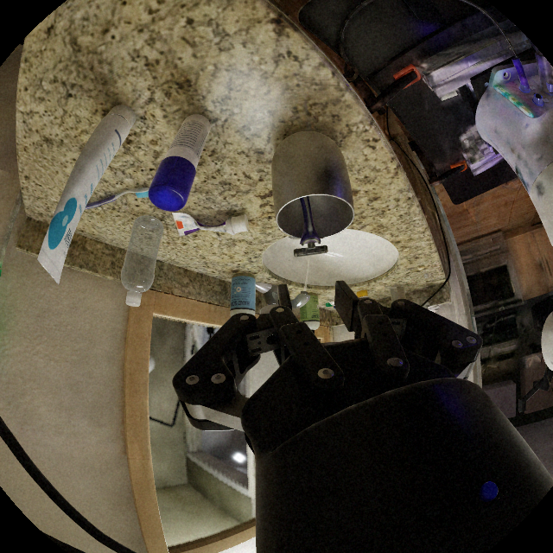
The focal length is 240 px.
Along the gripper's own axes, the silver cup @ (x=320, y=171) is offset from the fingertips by 1.8 cm right, 9.3 cm up and 6.0 cm forward.
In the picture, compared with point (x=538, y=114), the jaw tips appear lower.
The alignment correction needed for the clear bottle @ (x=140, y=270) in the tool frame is 23.5 cm left and 3.6 cm down.
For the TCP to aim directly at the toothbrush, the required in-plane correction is 21.7 cm left and 8.9 cm up.
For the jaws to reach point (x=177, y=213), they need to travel 18.6 cm left, 4.4 cm up and 24.5 cm forward.
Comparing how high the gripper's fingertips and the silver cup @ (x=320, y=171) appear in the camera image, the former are lower.
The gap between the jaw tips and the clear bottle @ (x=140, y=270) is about 29.5 cm.
